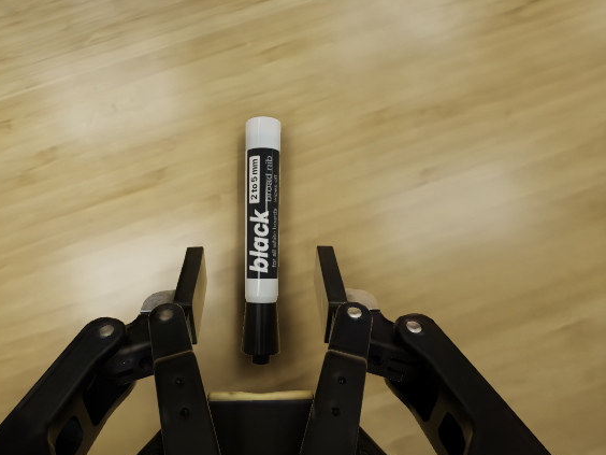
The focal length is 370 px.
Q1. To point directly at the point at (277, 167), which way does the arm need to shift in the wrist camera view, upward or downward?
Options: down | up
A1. up

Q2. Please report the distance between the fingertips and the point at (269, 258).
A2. 8 millimeters

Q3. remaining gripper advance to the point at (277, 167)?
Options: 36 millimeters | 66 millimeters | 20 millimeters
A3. 36 millimeters

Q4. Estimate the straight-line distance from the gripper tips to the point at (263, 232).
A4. 14 millimeters

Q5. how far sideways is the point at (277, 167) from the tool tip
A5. 9 millimeters to the right

